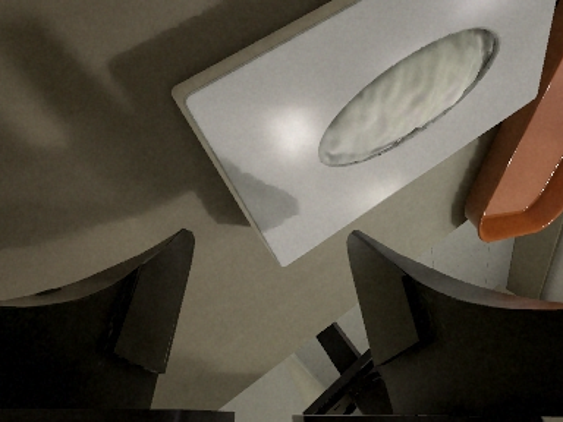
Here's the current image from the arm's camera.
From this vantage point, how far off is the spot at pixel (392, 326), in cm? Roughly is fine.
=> 10 cm
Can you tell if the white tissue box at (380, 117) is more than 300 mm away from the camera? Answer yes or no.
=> no
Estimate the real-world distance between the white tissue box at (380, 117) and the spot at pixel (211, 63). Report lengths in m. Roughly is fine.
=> 0.11 m
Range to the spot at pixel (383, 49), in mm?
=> 146 mm
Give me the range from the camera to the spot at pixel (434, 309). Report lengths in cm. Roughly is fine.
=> 8 cm
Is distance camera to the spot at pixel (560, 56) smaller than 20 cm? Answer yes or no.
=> no
